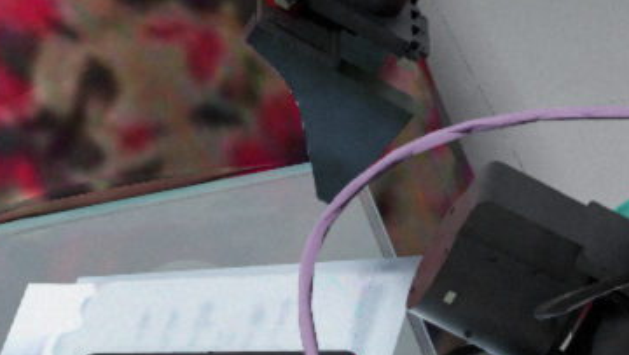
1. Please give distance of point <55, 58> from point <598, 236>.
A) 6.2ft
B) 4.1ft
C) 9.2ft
B)
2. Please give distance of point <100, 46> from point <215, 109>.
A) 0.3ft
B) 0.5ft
A)
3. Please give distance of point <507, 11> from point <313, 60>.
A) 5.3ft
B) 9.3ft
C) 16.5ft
A)
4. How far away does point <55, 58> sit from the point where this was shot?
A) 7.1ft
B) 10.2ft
B)
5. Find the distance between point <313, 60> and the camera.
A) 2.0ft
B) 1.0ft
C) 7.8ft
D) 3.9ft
C)
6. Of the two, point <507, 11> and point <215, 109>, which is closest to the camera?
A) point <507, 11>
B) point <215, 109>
B)
